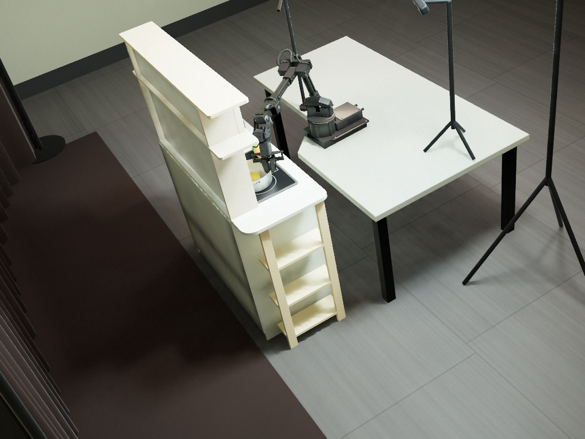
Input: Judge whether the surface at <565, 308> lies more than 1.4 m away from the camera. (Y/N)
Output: Y
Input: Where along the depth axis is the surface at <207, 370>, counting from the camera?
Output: 2.40 m
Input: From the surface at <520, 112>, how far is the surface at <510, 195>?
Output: 0.85 m
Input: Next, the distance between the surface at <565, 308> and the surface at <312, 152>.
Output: 1.01 m
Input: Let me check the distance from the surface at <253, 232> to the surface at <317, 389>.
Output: 0.58 m
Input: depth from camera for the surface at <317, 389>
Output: 2.27 m
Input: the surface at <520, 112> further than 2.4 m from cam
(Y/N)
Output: Y
